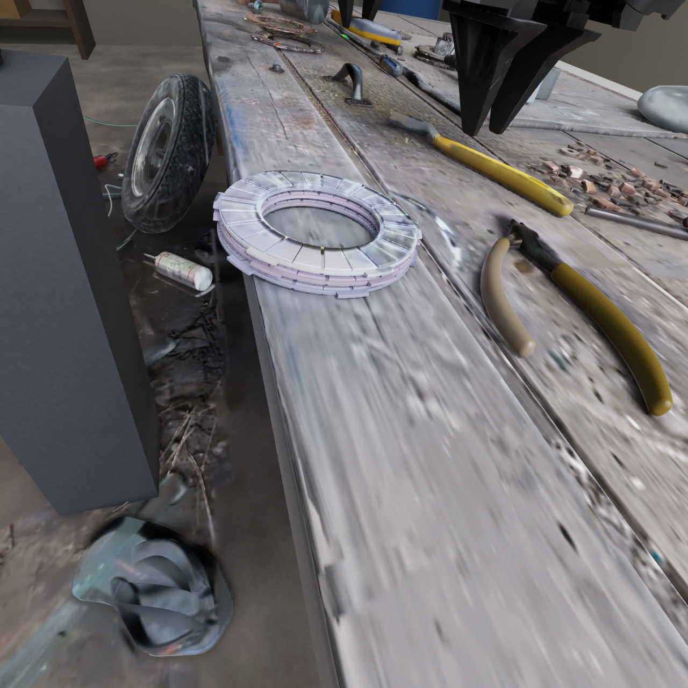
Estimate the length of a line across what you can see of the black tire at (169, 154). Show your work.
Physical size: about 40.6 cm
Edges: (144, 232), (195, 76)
Size in the image = sqrt((195 - 144)^2 + (232 - 76)^2) = 164 px
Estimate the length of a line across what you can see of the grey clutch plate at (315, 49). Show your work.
Physical size: about 9.4 cm
Edges: (252, 34), (324, 49)
Size in the image = sqrt((324 - 252)^2 + (49 - 34)^2) = 74 px
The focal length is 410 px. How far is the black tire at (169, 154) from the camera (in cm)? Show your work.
Depth = focal length * physical size / size in the image = 410 * 40.6 / 164 = 101.5 cm
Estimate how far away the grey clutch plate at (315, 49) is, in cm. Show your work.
Depth = focal length * physical size / size in the image = 410 * 9.4 / 74 = 52.1 cm
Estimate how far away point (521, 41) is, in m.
0.24
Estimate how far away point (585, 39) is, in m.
0.27
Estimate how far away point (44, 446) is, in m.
0.51
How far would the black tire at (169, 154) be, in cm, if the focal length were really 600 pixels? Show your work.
Depth = focal length * physical size / size in the image = 600 * 40.6 / 164 = 148.5 cm
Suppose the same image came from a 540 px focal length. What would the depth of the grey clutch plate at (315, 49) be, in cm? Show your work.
Depth = focal length * physical size / size in the image = 540 * 9.4 / 74 = 68.6 cm
